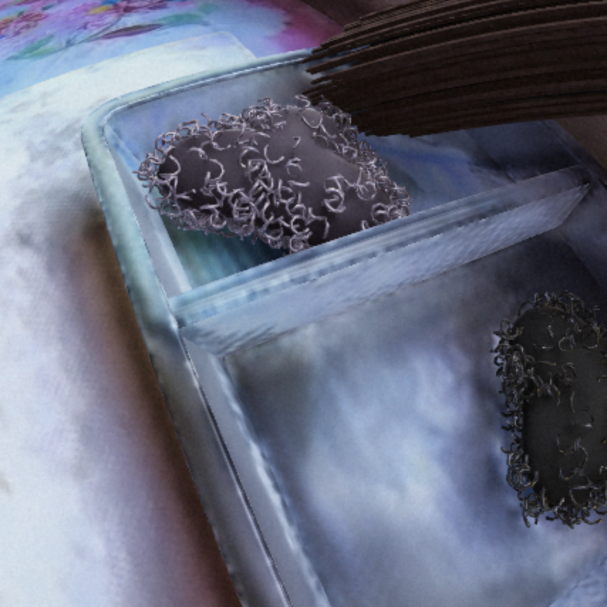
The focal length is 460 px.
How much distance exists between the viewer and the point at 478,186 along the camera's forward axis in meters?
0.168

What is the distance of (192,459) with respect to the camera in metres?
0.076

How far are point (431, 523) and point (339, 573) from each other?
2.5cm

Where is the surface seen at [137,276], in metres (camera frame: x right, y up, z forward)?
(-0.036, 0.006, 0.097)

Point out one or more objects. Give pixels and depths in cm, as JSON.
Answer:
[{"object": "brown stick broom", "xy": [583, 34], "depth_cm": 8.0}, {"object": "grey steel wool scrubber", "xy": [238, 167], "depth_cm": 12.3}]

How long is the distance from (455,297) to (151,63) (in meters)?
0.197

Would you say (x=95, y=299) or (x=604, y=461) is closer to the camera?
(x=604, y=461)

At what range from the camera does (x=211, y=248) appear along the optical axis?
142 mm

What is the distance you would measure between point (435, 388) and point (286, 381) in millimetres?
41

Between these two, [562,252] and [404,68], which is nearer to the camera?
[404,68]

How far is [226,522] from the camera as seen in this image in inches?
2.76

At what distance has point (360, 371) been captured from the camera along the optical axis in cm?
12.1

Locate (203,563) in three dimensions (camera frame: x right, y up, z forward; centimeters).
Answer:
(-2.1, -6.0, 9.3)

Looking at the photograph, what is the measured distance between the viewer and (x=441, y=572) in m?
0.093

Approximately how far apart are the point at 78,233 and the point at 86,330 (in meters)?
0.042

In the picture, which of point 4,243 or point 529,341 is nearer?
point 529,341

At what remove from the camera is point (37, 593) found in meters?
0.083

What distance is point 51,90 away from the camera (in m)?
0.206
